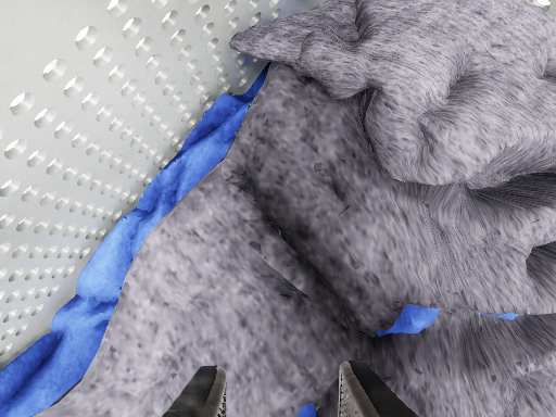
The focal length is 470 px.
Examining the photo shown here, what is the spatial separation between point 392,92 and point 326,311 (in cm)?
8.2

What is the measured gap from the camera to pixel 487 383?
0.154 meters

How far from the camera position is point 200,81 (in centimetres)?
17.1

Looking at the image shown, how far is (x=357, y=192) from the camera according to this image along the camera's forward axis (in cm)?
15.8

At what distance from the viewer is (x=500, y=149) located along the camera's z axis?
138mm

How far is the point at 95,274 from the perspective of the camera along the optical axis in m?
0.196

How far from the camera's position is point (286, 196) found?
0.163 meters

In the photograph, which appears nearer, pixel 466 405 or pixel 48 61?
pixel 48 61

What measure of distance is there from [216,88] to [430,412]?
14.6 cm

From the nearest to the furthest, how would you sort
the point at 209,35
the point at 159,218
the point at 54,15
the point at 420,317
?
1. the point at 54,15
2. the point at 209,35
3. the point at 420,317
4. the point at 159,218

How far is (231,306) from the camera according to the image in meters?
0.171

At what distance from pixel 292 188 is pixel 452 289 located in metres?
0.062

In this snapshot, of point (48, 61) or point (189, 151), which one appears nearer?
point (48, 61)

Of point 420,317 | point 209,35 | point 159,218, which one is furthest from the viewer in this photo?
point 159,218

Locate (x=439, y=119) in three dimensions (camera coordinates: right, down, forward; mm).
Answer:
(50, -27, 143)

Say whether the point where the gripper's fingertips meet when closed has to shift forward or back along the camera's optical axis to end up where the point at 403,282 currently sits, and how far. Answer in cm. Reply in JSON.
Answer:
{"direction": "forward", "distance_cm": 3.7}

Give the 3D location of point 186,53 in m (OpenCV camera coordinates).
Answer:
(-0.029, -0.049, 0.149)

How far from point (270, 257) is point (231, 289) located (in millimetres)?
19

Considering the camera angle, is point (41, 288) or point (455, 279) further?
point (41, 288)

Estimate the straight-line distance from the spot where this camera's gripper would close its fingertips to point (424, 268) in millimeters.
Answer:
66

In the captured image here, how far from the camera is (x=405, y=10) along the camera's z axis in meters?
0.152

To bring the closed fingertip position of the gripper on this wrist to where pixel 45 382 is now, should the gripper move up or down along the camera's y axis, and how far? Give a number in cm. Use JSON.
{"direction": "down", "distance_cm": 2.6}

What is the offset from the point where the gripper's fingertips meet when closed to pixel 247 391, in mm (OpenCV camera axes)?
(-13, 19, 51)

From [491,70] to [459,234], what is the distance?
5.3cm

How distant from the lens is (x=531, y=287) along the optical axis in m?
0.145

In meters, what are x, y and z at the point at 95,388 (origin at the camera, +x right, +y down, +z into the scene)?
(-0.066, 0.064, 0.167)

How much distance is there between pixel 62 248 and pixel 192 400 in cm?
10.4
